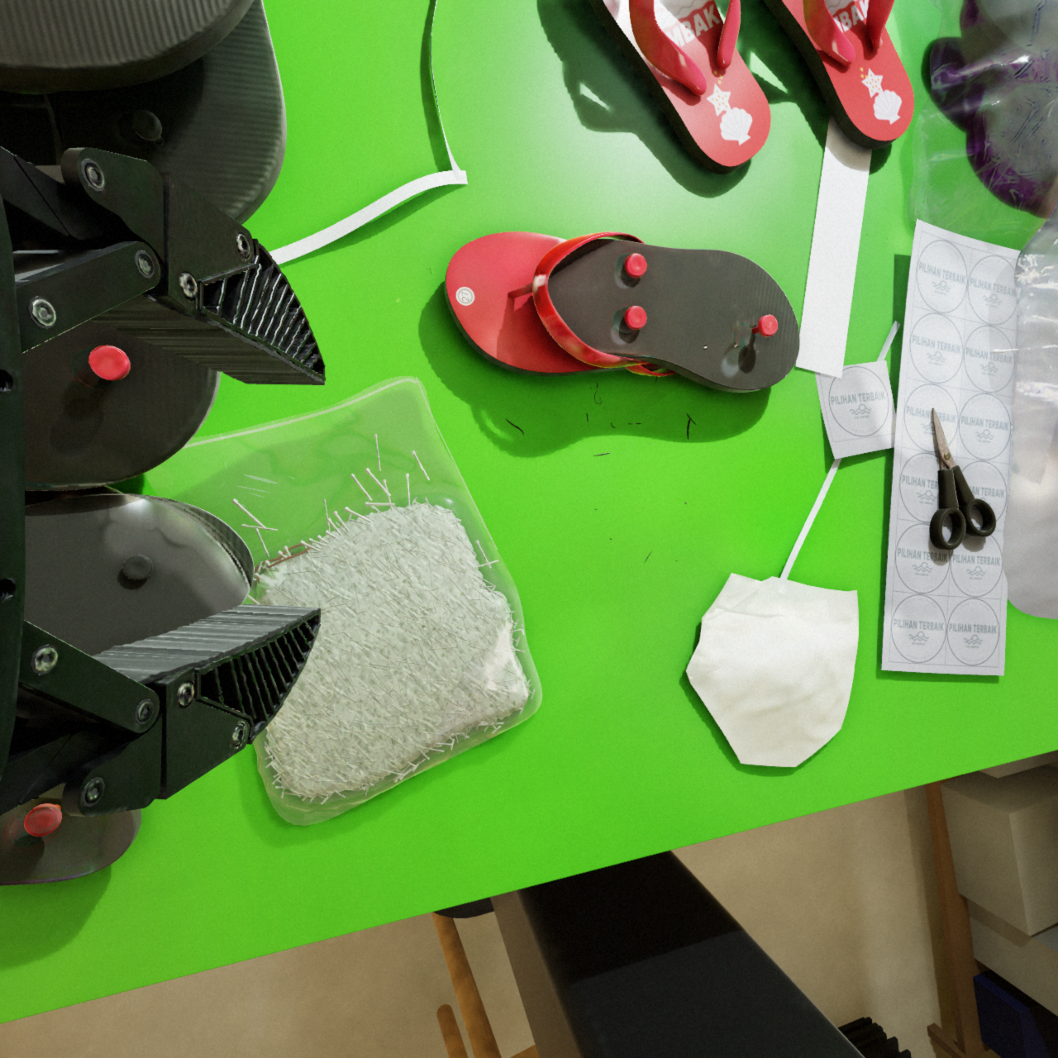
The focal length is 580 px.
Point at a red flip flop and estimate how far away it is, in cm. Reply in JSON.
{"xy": [657, 30], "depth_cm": 32.0}
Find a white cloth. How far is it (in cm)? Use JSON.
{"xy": [764, 690], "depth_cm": 35.0}
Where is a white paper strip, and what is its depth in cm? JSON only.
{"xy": [830, 220], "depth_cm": 38.5}
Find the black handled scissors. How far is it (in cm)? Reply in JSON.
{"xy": [955, 489], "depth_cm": 39.4}
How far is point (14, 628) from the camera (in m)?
0.071
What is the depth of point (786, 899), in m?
1.358
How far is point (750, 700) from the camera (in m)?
0.352
